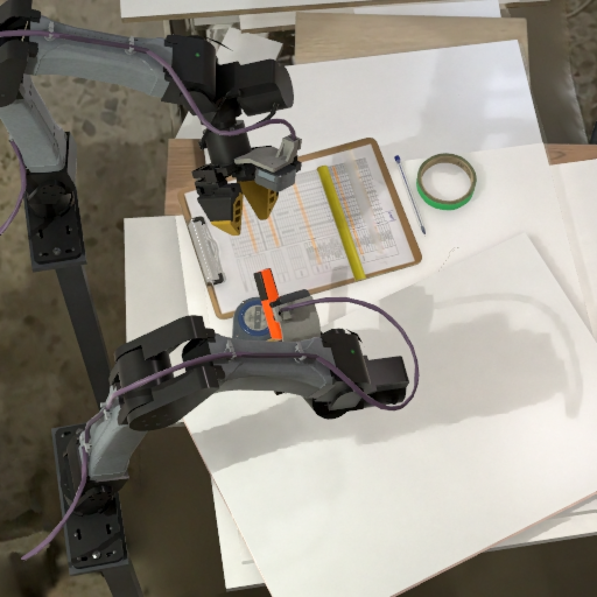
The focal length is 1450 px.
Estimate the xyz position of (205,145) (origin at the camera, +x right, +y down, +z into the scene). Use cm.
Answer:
(-12.3, -20.4, 192.2)

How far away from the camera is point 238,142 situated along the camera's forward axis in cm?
190.6

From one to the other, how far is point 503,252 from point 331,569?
0.542 metres

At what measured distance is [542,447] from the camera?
6.585ft

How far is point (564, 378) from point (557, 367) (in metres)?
0.018

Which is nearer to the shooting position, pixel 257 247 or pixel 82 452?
pixel 82 452

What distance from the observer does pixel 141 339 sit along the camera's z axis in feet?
5.414

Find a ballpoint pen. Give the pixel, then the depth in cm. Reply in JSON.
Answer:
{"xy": [400, 170], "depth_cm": 220.7}

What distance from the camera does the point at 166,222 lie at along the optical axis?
2.239 meters

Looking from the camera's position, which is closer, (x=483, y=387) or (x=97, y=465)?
(x=97, y=465)

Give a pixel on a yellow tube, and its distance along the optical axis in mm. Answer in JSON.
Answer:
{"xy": [324, 175], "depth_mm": 2202}

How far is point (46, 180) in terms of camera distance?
2.037 meters

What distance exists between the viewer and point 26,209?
7.097 ft

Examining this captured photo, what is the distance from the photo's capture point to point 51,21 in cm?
177.6

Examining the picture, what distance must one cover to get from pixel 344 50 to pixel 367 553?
0.978 meters

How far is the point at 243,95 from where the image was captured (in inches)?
73.47

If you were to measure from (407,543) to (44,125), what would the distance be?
2.446ft

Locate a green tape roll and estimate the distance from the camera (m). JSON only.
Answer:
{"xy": [434, 160], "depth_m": 2.205}

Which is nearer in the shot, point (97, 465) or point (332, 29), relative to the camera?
point (97, 465)

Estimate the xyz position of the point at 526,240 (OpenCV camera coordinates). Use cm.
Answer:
(33.8, -8.6, 214.4)
